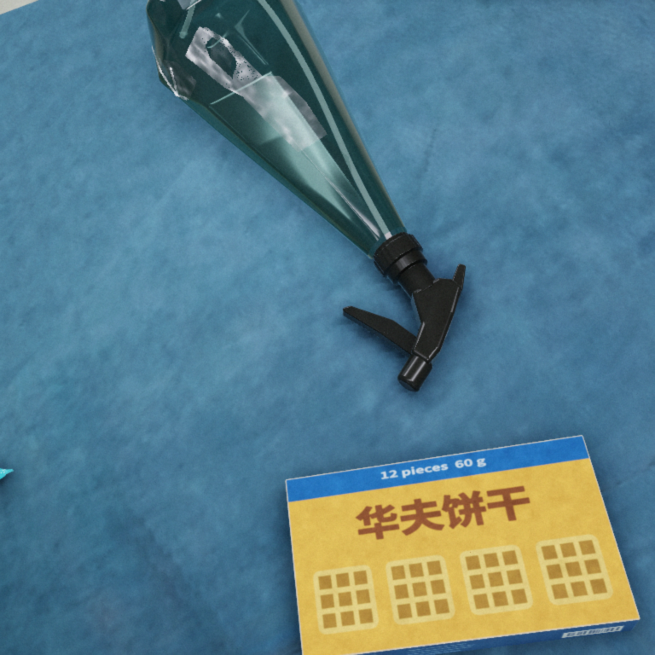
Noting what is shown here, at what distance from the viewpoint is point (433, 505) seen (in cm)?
48.9

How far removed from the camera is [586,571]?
465mm

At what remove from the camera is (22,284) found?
61.7 centimetres

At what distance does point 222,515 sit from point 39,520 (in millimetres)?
103

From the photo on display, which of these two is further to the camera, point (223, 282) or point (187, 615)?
point (223, 282)

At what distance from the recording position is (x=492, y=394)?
1.783 feet

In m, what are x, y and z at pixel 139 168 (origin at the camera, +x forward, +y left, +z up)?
(0.655, 0.129, 0.109)

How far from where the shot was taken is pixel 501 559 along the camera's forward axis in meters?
0.472

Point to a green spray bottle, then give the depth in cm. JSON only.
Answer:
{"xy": [214, 54], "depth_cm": 58.3}

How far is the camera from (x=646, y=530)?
1.628 feet

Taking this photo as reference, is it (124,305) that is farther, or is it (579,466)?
(124,305)

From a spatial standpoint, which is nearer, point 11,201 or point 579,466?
point 579,466

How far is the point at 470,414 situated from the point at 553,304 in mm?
87

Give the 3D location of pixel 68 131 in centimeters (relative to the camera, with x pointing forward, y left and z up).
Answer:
(67.9, 18.3, 13.9)

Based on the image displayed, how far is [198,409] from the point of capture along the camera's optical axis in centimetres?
55.8

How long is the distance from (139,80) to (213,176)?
0.112 m

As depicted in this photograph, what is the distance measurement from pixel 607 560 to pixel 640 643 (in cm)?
4.5

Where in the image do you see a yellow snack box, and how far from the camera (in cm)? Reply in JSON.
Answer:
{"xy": [384, 589], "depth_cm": 47.1}

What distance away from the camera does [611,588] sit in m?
0.460
